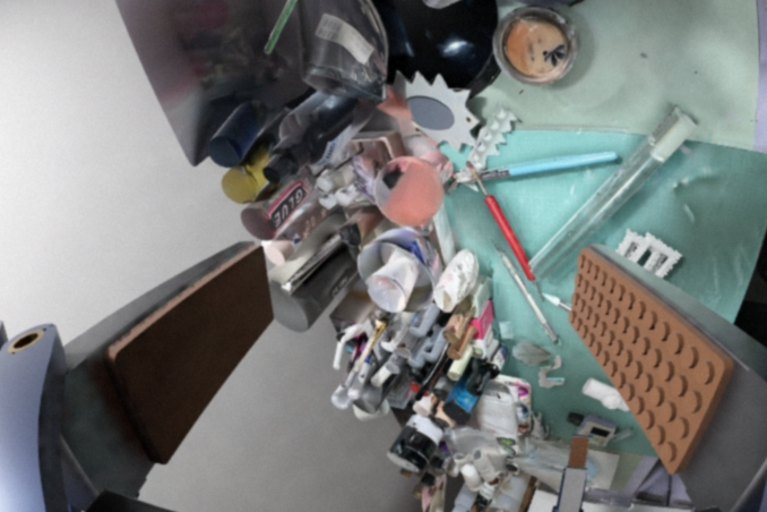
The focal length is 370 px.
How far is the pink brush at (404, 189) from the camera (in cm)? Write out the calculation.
Physical size ~ 4.9 cm
Edge pixels: (373, 189), (443, 189)
Apparent size = 443 - 373 = 70 px
Depth = focal length * physical size / apparent size = 370 * 4.9 / 70 = 25.9 cm
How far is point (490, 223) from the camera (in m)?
0.332
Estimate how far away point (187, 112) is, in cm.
24.5
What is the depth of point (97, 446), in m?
0.034
